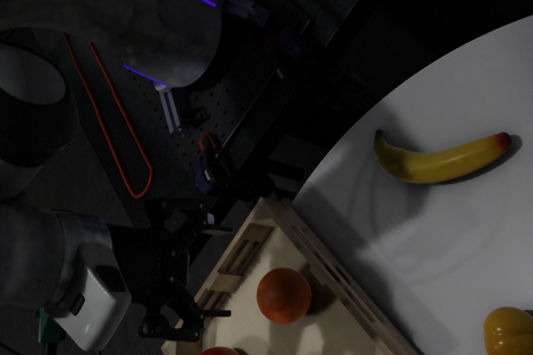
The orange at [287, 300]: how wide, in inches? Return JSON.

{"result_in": 2.8}

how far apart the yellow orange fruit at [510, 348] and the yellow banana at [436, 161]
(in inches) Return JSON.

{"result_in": 8.7}

